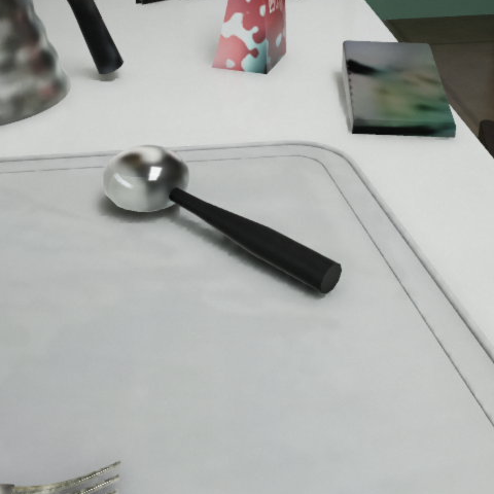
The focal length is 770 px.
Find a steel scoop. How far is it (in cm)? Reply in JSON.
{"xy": [138, 187], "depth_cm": 46.2}
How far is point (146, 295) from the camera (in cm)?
40.8
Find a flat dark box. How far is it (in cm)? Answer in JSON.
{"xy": [382, 77], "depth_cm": 62.3}
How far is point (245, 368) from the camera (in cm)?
35.4
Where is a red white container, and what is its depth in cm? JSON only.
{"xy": [263, 33], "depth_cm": 68.8}
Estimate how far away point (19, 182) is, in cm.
53.0
